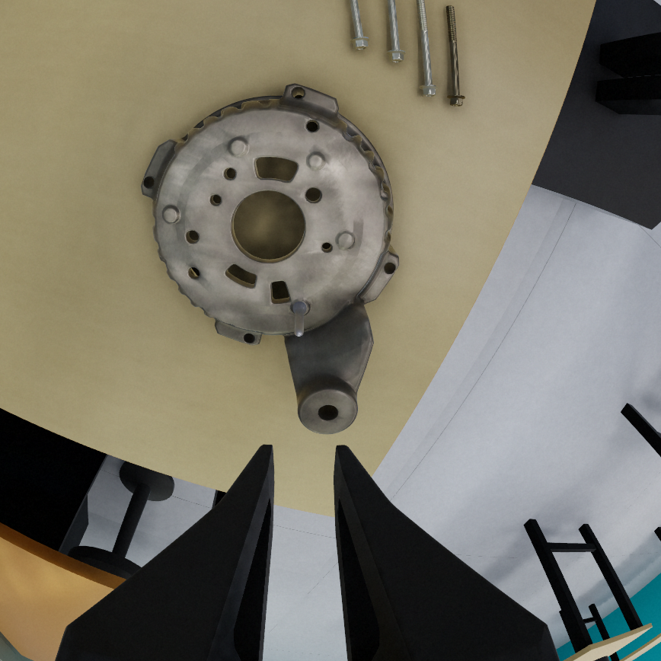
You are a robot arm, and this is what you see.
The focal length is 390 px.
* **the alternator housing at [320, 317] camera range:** 20.1cm
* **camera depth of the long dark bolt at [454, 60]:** 17.6cm
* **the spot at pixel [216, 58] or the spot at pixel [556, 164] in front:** The spot at pixel [216, 58]
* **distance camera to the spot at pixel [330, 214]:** 17.7cm
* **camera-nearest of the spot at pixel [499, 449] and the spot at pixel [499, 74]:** The spot at pixel [499, 74]
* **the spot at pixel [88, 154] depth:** 19.0cm
